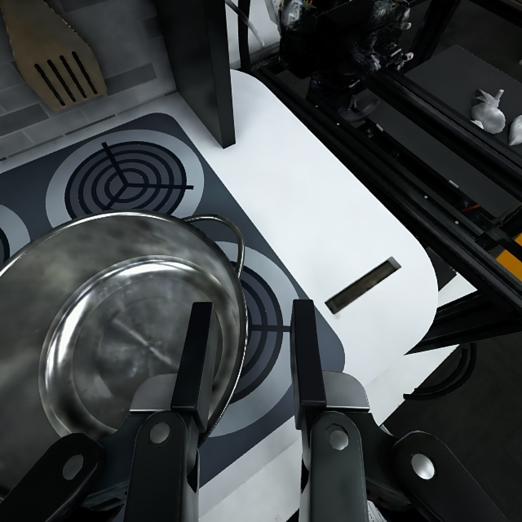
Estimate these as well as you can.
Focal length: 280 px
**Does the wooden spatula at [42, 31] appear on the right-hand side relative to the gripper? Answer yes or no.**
no

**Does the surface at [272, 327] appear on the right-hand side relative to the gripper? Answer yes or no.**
yes

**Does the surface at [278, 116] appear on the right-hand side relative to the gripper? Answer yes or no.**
yes

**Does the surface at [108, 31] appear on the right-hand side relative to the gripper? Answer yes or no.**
no

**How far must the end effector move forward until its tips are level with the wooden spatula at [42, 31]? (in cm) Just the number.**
15.3

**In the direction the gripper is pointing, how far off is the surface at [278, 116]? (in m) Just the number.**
0.205

